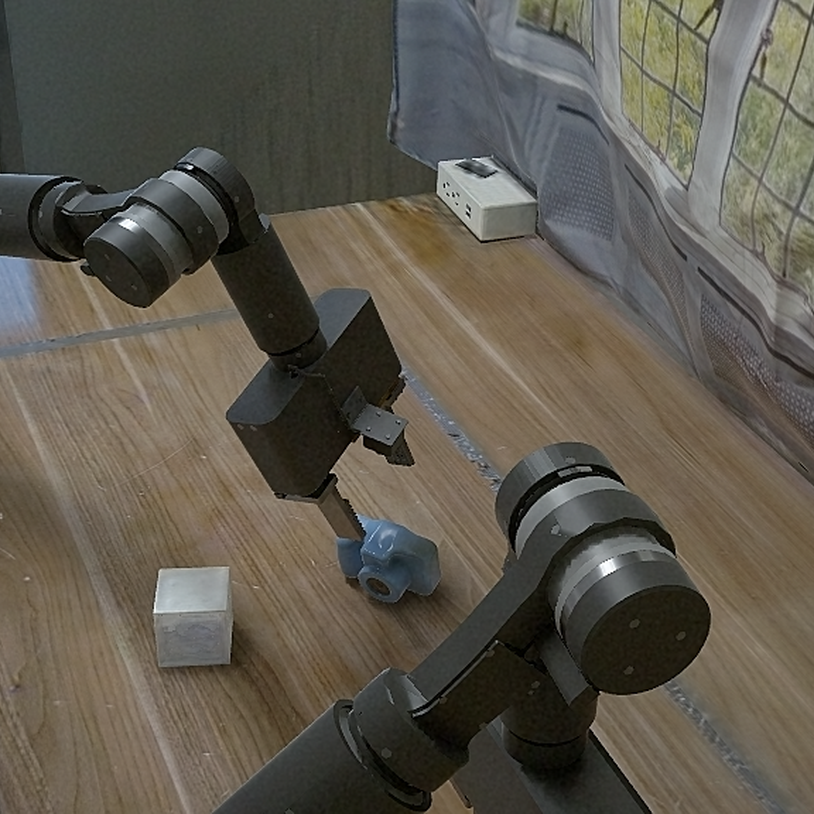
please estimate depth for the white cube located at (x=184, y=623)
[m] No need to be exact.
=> approximately 1.1 m
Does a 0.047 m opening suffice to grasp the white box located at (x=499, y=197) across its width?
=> no
